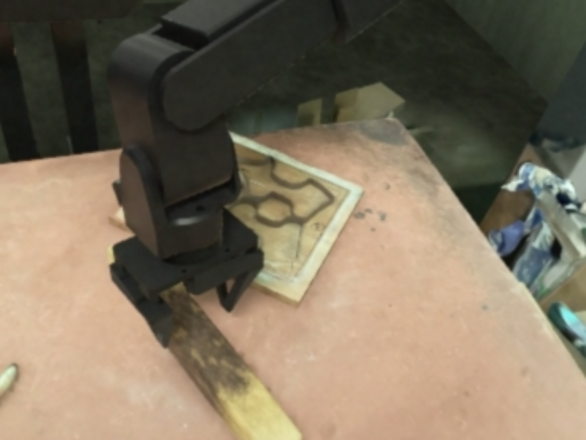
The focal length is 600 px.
Say which is more distant from the camera: the point at (x=546, y=192) or the point at (x=215, y=58). the point at (x=546, y=192)
Is it the case that the point at (x=223, y=228) lies farther from the camera than the point at (x=234, y=16)? True or false? true
Give the depth of the point at (x=131, y=40) relative to the camera. Spell it out. four hundred eighteen millimetres
How far off is the point at (x=328, y=228) from whoever took this picture? Spell it out. seven hundred forty-two millimetres
How far from the point at (x=131, y=40) is the point at (x=223, y=228)? Spell it out. one hundred seventy millimetres
how far is the point at (x=546, y=192) from the point at (x=215, y=58) in real life
Spell it out. seven hundred forty-six millimetres
